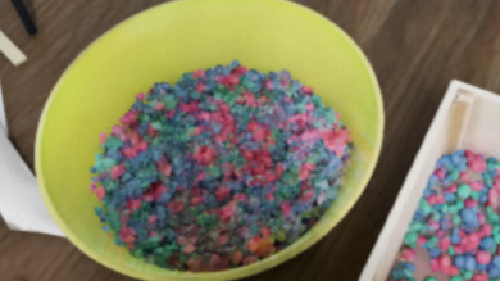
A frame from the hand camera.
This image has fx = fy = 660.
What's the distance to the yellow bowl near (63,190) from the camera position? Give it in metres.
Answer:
It's about 0.324 m away.
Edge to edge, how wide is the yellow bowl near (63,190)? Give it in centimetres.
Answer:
Approximately 17.5 cm.
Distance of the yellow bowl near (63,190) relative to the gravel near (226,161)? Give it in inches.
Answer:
Looks like 3.4 in.
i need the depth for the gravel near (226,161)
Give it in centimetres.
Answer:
36.4 cm from the camera.
